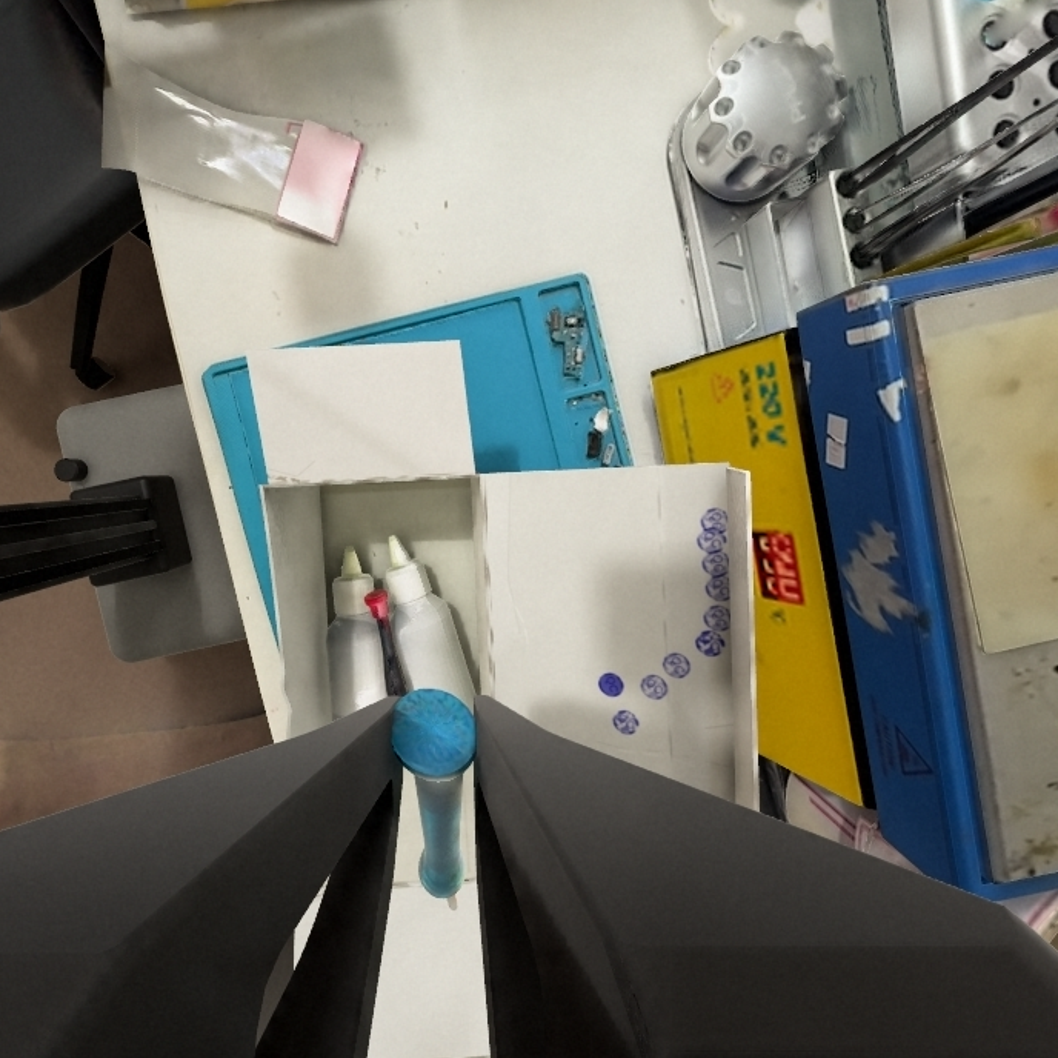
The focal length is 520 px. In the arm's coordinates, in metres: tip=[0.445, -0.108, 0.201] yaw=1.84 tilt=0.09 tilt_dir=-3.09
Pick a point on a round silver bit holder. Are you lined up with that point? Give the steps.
Round silver bit holder: pixel (755, 120)
Spot straight below the gripper: (445, 549)
Gap right in the image ≈ 0.157 m
Gap up in the image ≈ 0.221 m
Image right, in the arm's axes = (cos(yaw), sin(yaw)) = (cos(1.84), sin(1.84)) = (-0.266, 0.964)
Image up, in the arm's axes = (-sin(yaw), cos(yaw)) = (-0.964, -0.266)
Move = gap right × image right + gap up × image up = 0.157 × (-0.266, 0.964) + 0.221 × (-0.964, -0.266) = (-0.255, 0.093) m
Target = tip + move = (0.445, -0.108) + (-0.255, 0.093) = (0.190, -0.015) m
Distance to move = √((-0.255)² + 0.093²) = 0.271 m
Lined up (within 0.02 m)? 0.271 ≥ 0.02, so no
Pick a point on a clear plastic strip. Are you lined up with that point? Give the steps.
Clear plastic strip: pixel (248, 159)
Spot straight below the gripper: (445, 549)
Gap right in the image ≈ -0.113 m
Gap up in the image ≈ 0.225 m
Image right, in the arm's axes = (cos(yaw), sin(yaw)) = (cos(1.84), sin(1.84)) = (-0.266, 0.964)
Image up, in the arm's axes = (-sin(yaw), cos(yaw)) = (-0.964, -0.266)
Move = gap right × image right + gap up × image up = -0.113 × (-0.266, 0.964) + 0.225 × (-0.964, -0.266) = (-0.187, -0.169) m
Target = tip + move = (0.445, -0.108) + (-0.187, -0.169) = (0.258, -0.277) m
Distance to move = √((-0.187)² + (-0.169)²) = 0.252 m
Lined up (within 0.02 m)? 0.252 ≥ 0.02, so no
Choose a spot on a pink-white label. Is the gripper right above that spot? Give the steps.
Pink-white label: pixel (323, 196)
Spot straight below the gripper: (445, 549)
Gap right in the image ≈ -0.070 m
Gap up in the image ≈ 0.205 m
Image right, in the arm's axes = (cos(yaw), sin(yaw)) = (cos(1.84), sin(1.84)) = (-0.266, 0.964)
Image up, in the arm's axes = (-sin(yaw), cos(yaw)) = (-0.964, -0.266)
Move = gap right × image right + gap up × image up = -0.070 × (-0.266, 0.964) + 0.205 × (-0.964, -0.266) = (-0.179, -0.122) m
Target = tip + move = (0.445, -0.108) + (-0.179, -0.122) = (0.266, -0.230) m
Distance to move = √((-0.179)² + (-0.122)²) = 0.217 m
Lined up (within 0.02 m)? 0.217 ≥ 0.02, so no
